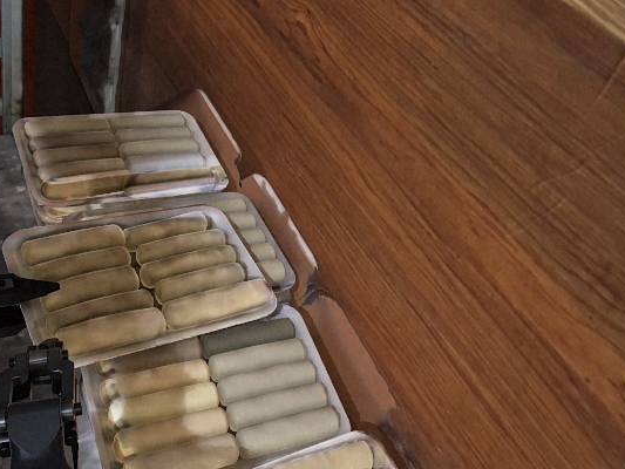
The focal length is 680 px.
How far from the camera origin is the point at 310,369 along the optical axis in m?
0.573

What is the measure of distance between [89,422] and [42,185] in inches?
9.11

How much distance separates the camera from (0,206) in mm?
729

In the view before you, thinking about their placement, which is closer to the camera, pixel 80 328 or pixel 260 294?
pixel 80 328

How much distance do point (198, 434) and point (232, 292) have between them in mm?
120

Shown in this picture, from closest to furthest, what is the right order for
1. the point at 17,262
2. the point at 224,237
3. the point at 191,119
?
the point at 17,262 < the point at 224,237 < the point at 191,119

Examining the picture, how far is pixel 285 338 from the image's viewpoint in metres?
0.598

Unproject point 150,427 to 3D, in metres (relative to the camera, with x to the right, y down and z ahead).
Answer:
(-0.120, 0.143, 0.503)

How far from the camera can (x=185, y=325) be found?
0.548 m

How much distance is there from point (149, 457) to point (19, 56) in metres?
0.491

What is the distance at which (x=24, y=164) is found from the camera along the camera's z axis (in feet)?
2.222

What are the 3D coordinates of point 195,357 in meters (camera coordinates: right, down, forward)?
(-0.097, 0.102, 0.563)

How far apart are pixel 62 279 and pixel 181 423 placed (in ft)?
0.501

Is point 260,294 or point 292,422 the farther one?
point 260,294

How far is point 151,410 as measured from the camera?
513 millimetres

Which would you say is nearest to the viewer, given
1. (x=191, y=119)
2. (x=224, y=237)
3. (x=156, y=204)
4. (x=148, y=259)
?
(x=148, y=259)

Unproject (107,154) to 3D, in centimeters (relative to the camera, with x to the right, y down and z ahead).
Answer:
(-21.5, -8.4, 70.9)

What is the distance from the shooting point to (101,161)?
0.696m

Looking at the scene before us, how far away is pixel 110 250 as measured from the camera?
1.882 feet

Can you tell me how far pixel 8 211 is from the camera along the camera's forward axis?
727 millimetres

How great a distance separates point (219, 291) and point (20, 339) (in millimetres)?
202

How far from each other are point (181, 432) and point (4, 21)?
0.495 m
